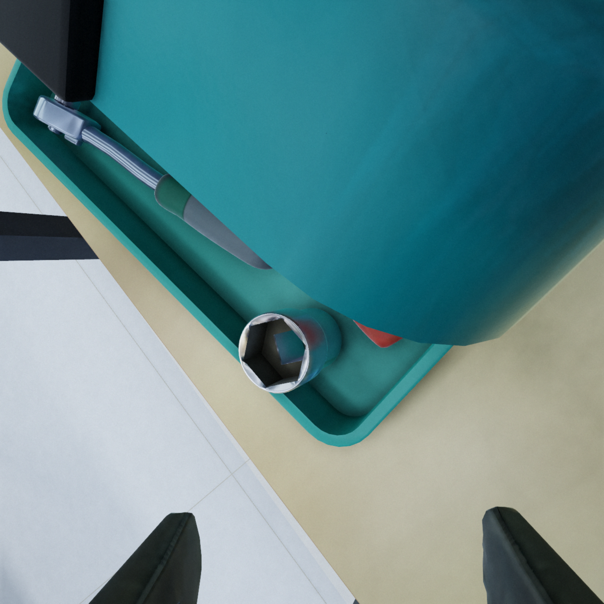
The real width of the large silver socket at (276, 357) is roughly 3.0 cm.
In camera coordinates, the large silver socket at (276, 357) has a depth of 20.9 cm.
